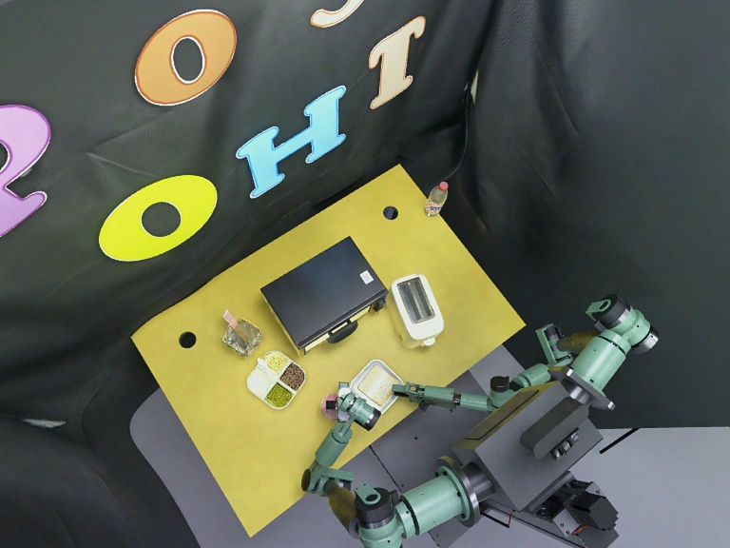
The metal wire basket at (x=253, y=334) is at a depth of 1.79 m.
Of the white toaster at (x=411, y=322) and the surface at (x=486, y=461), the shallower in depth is the surface at (x=486, y=461).
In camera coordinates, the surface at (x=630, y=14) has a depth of 1.10 m.
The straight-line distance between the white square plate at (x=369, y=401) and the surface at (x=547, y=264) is 0.82 m.
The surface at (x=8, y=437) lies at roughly 1.39 m from the camera.
